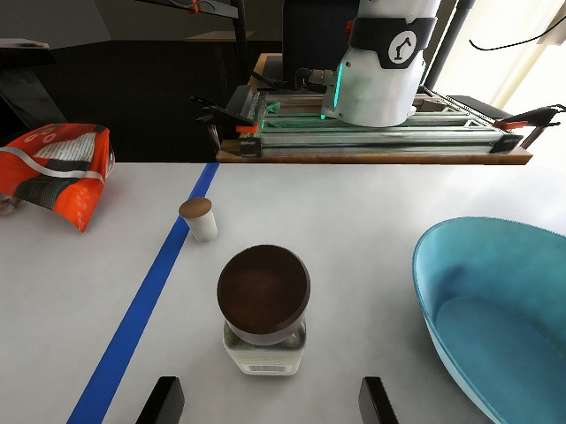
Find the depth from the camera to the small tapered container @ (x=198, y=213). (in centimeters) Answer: It's 21 centimeters away.
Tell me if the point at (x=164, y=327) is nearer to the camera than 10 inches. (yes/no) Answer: yes
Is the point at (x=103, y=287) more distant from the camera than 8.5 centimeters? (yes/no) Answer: yes
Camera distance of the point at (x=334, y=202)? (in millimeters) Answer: That's 294 millimeters.
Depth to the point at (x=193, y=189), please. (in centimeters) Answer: Depth: 32 centimeters.
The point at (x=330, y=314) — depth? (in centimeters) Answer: About 19 centimeters.
